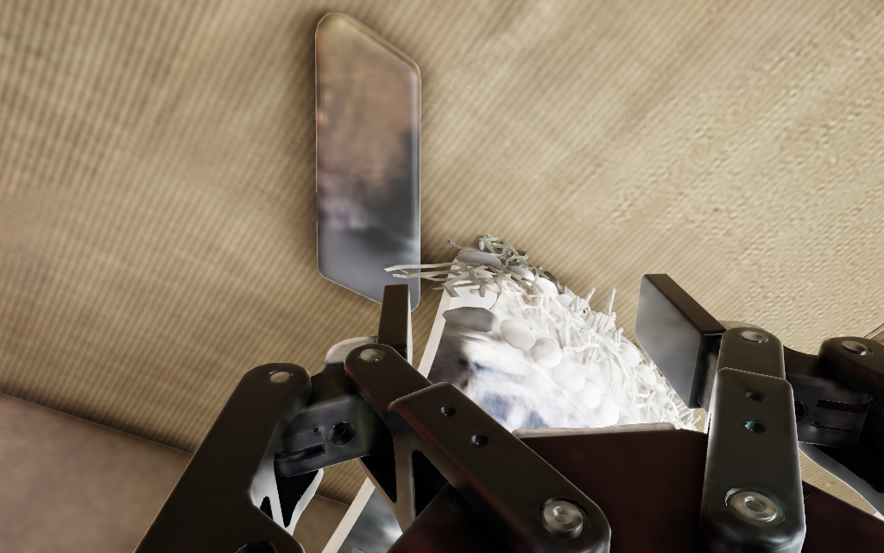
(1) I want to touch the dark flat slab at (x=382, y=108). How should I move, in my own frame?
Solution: In the tool frame, the dark flat slab at (x=382, y=108) is offset from the fingertips by 44 mm to the left, 48 mm up and 82 mm forward.
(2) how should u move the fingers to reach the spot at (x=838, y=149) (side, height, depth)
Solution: For the tool tip to get to the spot at (x=838, y=149), move it 168 mm to the right, 25 mm up and 102 mm forward.
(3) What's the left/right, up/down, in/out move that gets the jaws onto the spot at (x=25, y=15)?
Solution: In gripper coordinates, the offset from the fingertips to the spot at (x=25, y=15) is 179 mm to the left, 82 mm up and 88 mm forward.
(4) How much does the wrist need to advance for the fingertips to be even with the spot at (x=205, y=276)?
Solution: Along the tool axis, the spot at (x=205, y=276) sits beyond the tool tip by 118 mm.
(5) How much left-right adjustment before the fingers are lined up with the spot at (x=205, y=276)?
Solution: To line the gripper up with the spot at (x=205, y=276), it needs to move 141 mm to the left.
